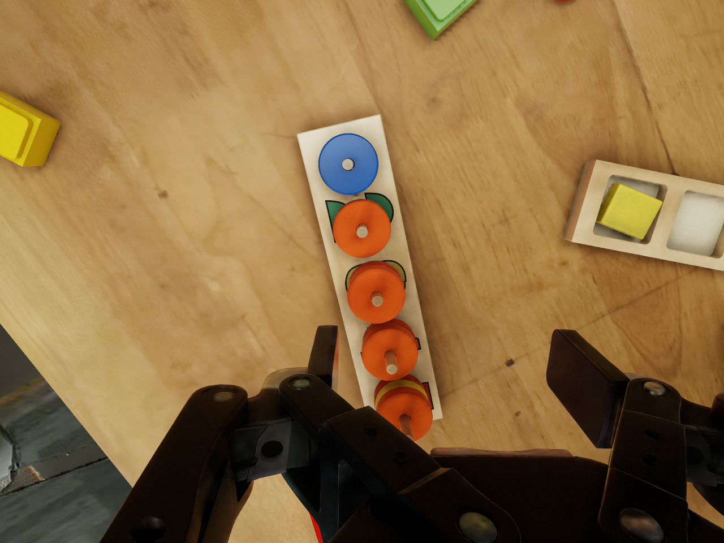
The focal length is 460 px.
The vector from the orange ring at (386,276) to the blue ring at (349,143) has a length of 8.3 centimeters.
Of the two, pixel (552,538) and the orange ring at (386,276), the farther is the orange ring at (386,276).
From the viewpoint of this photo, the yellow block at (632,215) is 29.4 centimeters away.
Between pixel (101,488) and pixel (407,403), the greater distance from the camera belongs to pixel (101,488).
